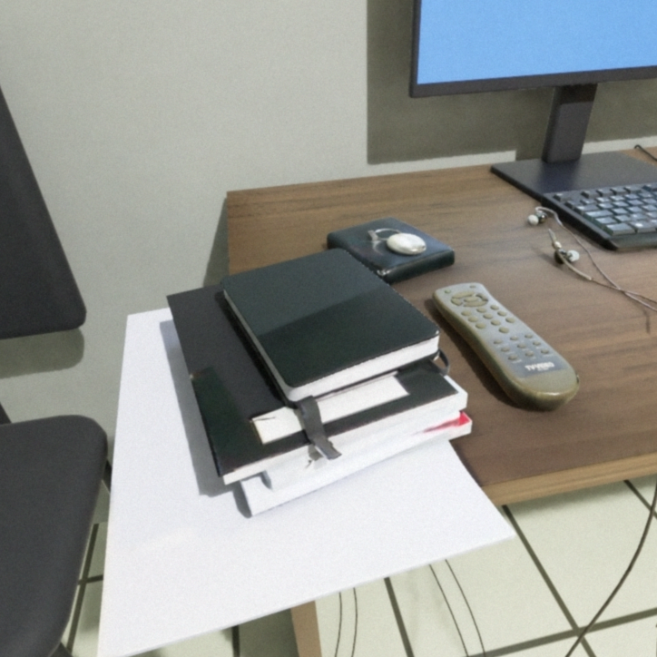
Prompt: What's the depth of point x=116, y=70 in this frame?
Response: 25.7 in

Prompt: Is the separation between the white sheets at pixel x=279, y=477 and the camera under 16 in?
Response: yes

Prompt: which one is more distant point x=348, y=212 or the black diary at pixel x=313, y=306
Response: point x=348, y=212

Prompt: Need the farther of the olive green remote at pixel x=473, y=303 and the black exercise book at pixel x=214, y=344 from the camera.
Response: the olive green remote

Prompt: Camera-to-point x=529, y=214 range?
Response: 24.5 in

Prompt: what is distance of point x=263, y=567 to the camera
Response: 9.6 in

